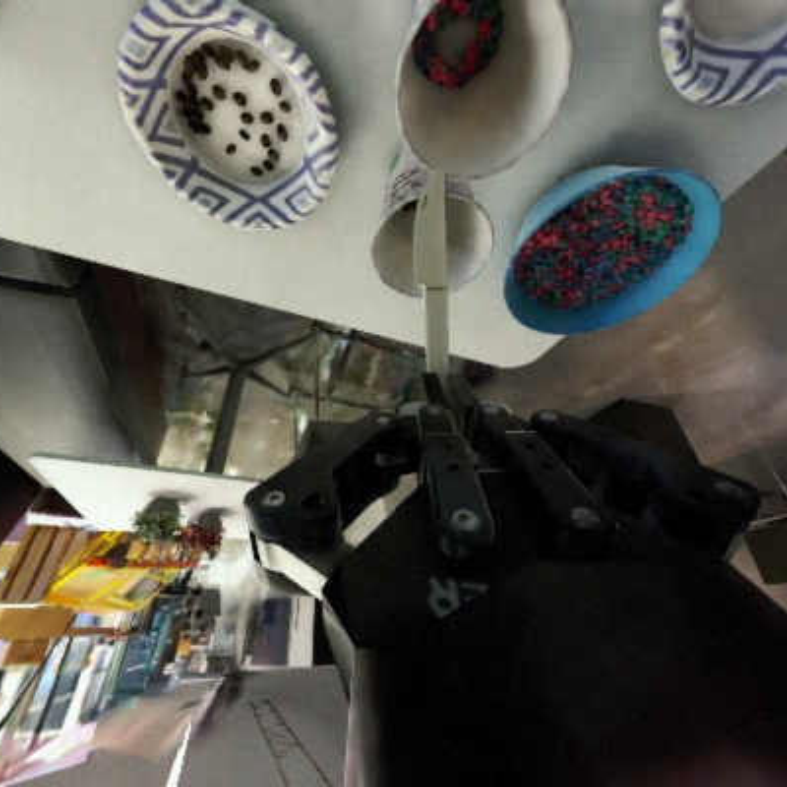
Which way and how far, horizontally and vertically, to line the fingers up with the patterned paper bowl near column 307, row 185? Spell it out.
Left: eight centimetres, then up: ten centimetres
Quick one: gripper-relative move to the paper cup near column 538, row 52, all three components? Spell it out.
Right: six centimetres, then up: sixteen centimetres, then forward: ten centimetres
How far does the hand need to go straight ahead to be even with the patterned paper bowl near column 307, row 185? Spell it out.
Twenty centimetres
